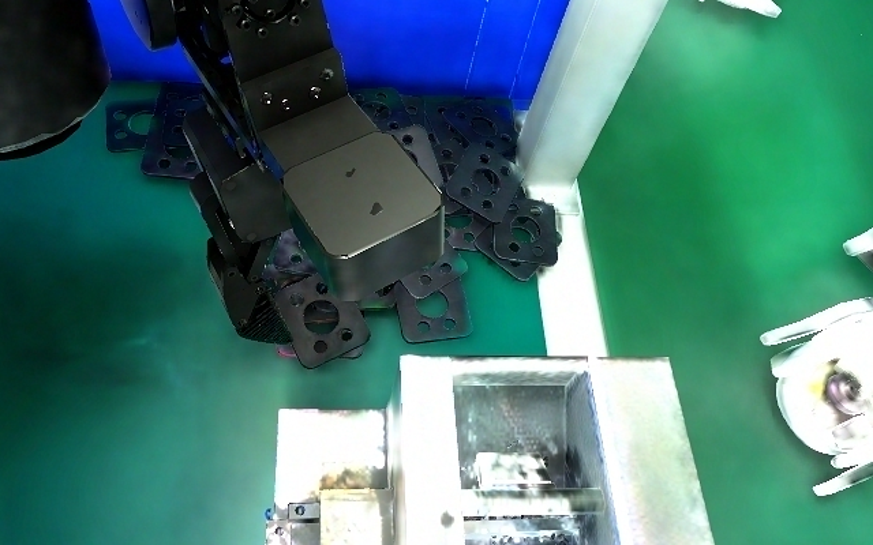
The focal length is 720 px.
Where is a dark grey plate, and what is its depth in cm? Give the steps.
Position in the image: (295, 314)
Endpoints: (302, 280), (339, 356)
Apparent size = sqrt((339 - 302)^2 + (356 - 280)^2) = 85 px
Physical size ≈ 5.8 cm
Distance = focal length * physical size / apparent size = 720 * 5.8 / 85 = 49.1 cm
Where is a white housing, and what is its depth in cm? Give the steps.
Position in the image: (835, 388)
Endpoints: (815, 314), (861, 482)
Apparent size = sqrt((861 - 815)^2 + (482 - 314)^2) = 174 px
Physical size ≈ 11.4 cm
Distance = focal length * physical size / apparent size = 720 * 11.4 / 174 = 47.2 cm
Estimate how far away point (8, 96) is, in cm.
23.2
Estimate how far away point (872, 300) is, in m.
0.51
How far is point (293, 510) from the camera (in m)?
0.35
